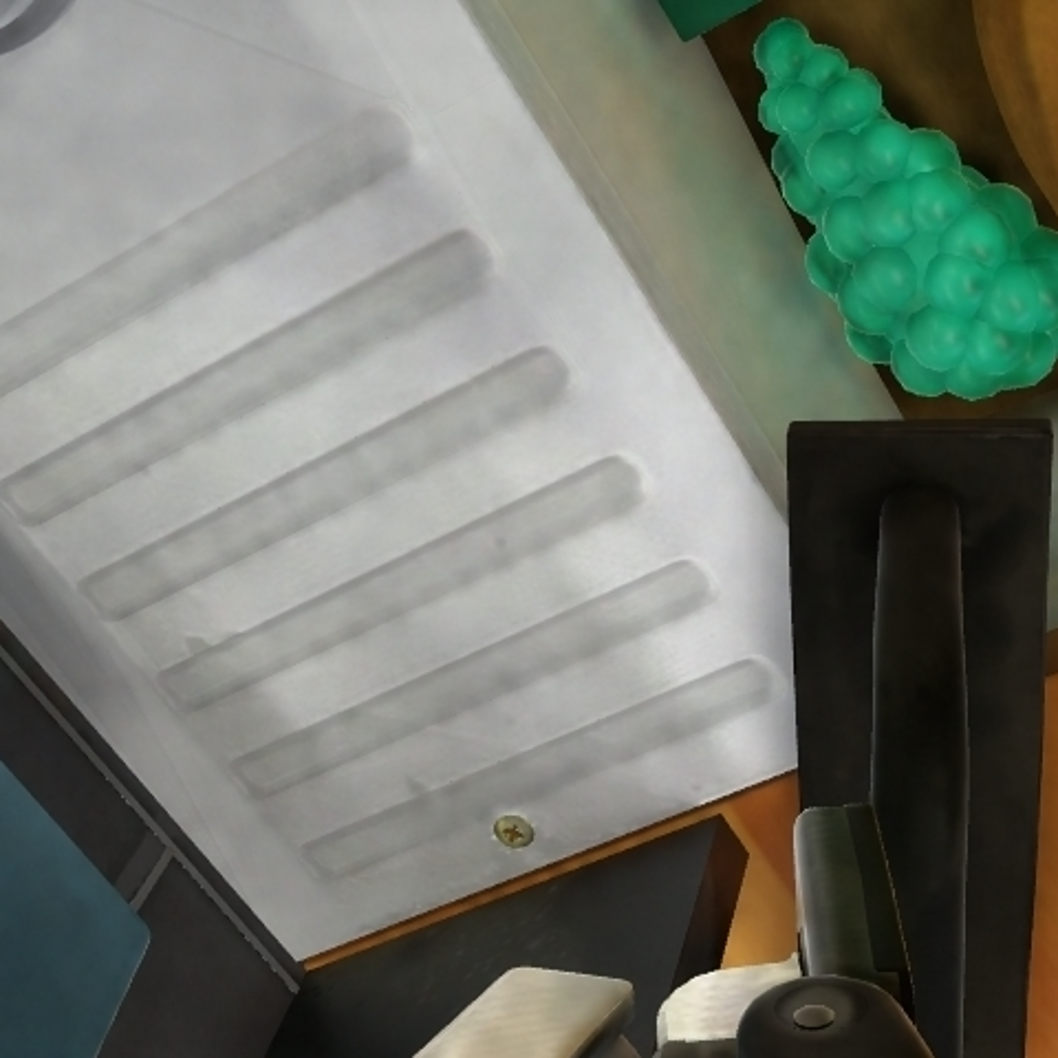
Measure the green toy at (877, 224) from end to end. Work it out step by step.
Actual span ≈ 6.1 cm
Endpoints: (776, 144), (1053, 363)
Span in pixels = √((1053 - 776)² + (363 - 144)²) = 353 px
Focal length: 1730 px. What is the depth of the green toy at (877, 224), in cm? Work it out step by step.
Depth = focal length × actual span / span in pixels = 1730 × 6.1 / 353 = 29.9 cm
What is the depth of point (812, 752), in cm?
24.7
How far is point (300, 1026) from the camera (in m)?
0.28
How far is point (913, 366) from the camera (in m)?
0.30
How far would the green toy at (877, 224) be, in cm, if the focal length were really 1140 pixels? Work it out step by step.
Depth = focal length × actual span / span in pixels = 1140 × 6.1 / 353 = 19.7 cm
